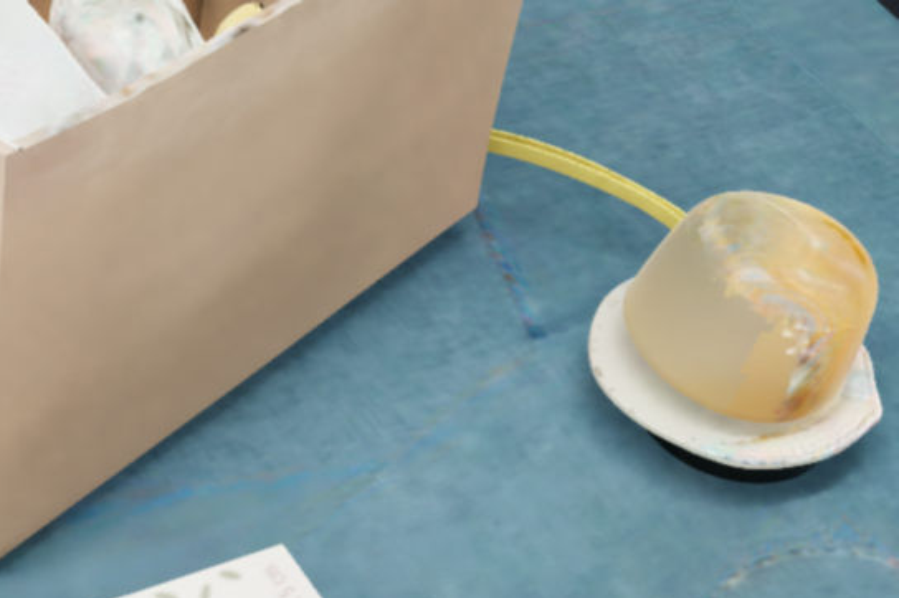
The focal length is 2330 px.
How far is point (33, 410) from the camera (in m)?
0.623
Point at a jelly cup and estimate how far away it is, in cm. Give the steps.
Location: (742, 331)
Opposite edges: (588, 336), (869, 326)
Apparent span = √((869 - 588)² + (336 - 326)²) = 281 px
Actual span ≈ 8.9 cm
Distance = focal length · actual span / apparent span = 2330 · 8.9 / 281 = 73.8 cm
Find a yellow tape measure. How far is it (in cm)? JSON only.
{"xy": [595, 172], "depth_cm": 78.7}
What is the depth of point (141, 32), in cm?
65.9
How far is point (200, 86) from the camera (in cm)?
59.1
